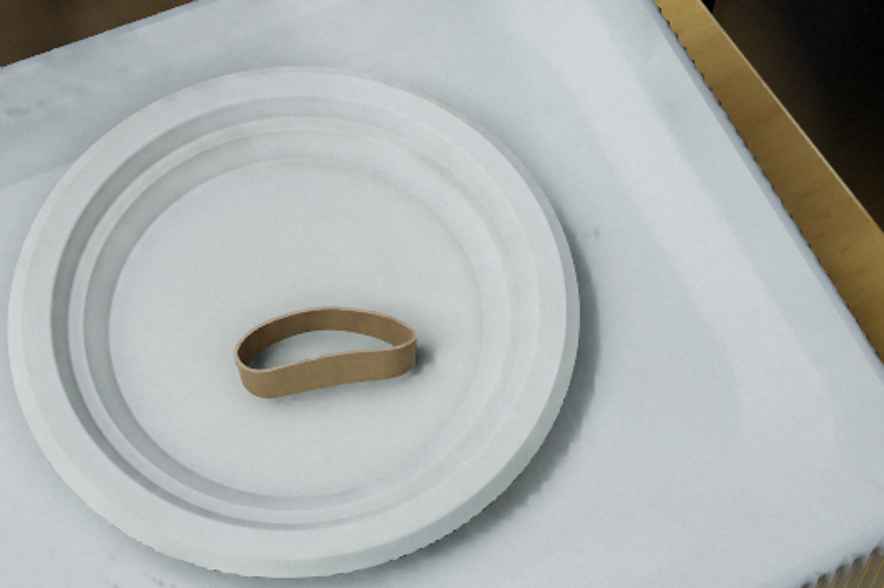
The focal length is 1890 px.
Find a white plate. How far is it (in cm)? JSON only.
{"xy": [341, 160], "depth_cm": 61.8}
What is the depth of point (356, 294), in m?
0.59
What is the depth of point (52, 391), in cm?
55.5
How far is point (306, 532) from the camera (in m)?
0.54
